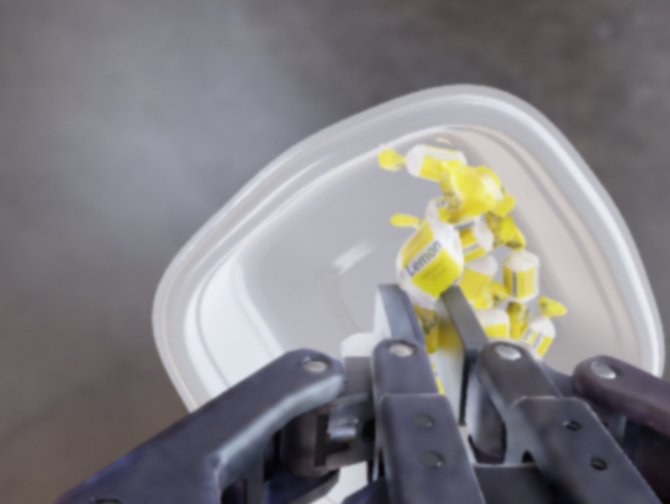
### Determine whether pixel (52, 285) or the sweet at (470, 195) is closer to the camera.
It's the sweet at (470, 195).

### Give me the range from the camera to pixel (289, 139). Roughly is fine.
Approximately 25 cm.

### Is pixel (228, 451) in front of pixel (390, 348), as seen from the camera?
Yep

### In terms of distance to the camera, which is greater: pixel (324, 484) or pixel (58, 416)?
pixel (58, 416)

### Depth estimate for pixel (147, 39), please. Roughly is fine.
Pixel (147, 39) sits about 24 cm away.

